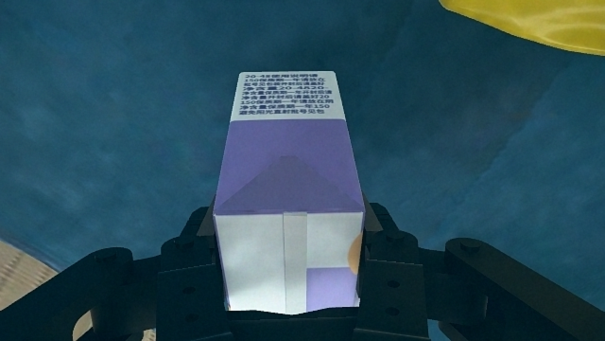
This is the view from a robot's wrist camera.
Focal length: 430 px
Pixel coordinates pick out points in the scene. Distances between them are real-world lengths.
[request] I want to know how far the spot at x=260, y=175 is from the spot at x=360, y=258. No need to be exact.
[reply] ~4 centimeters
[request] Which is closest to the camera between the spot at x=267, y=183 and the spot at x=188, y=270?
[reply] the spot at x=188, y=270
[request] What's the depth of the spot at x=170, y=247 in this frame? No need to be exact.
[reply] ~11 centimeters
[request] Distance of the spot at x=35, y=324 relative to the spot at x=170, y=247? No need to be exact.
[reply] ~4 centimeters
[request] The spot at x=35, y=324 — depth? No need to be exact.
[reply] ~8 centimeters
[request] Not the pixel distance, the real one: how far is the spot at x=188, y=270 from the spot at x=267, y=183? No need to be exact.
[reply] ~3 centimeters
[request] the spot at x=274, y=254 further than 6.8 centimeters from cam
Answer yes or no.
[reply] yes
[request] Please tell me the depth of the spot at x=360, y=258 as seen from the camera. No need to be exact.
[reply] ~12 centimeters
